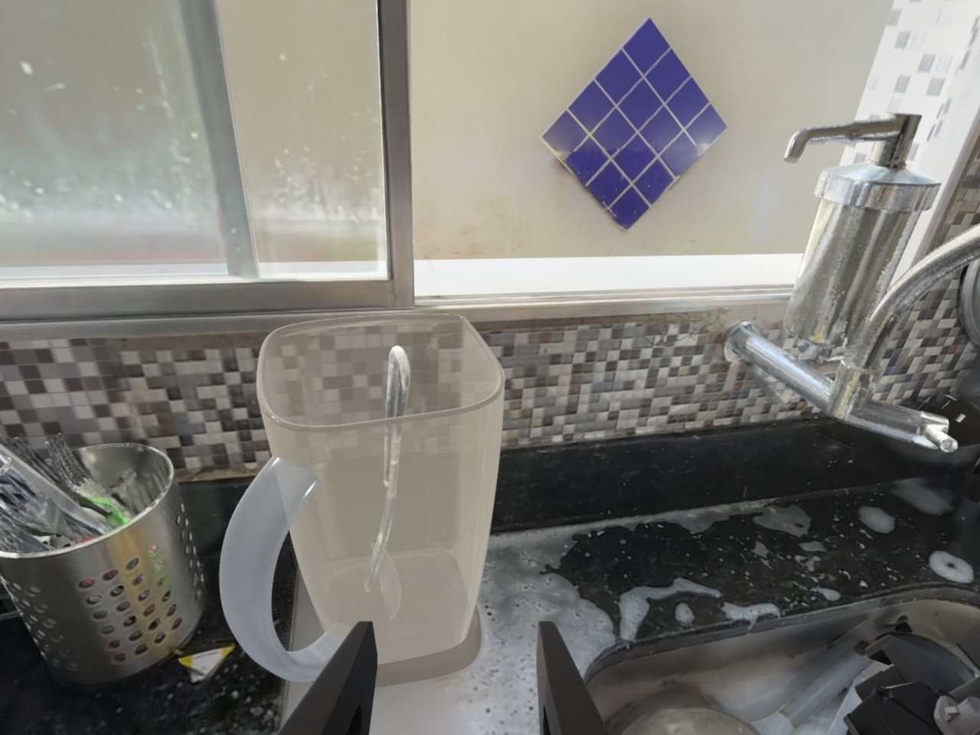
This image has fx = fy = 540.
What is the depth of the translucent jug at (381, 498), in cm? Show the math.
True span: about 15.1 cm
Endpoints: (249, 485), (493, 509)
Span in the image = sqrt((493 - 249)^2 + (509 - 485)^2) = 245 px
Distance from the camera = focal length * true span / span in the image = 540 * 15.1 / 245 = 33.3 cm
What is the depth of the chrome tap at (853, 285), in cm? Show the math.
True span: about 21.3 cm
Endpoints: (812, 404), (915, 113)
Span in the image = sqrt((915 - 812)^2 + (404 - 113)^2) = 309 px
Distance from the camera = focal length * true span / span in the image = 540 * 21.3 / 309 = 37.2 cm
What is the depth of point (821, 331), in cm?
42.5
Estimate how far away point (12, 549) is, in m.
0.337
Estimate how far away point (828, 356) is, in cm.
44.7
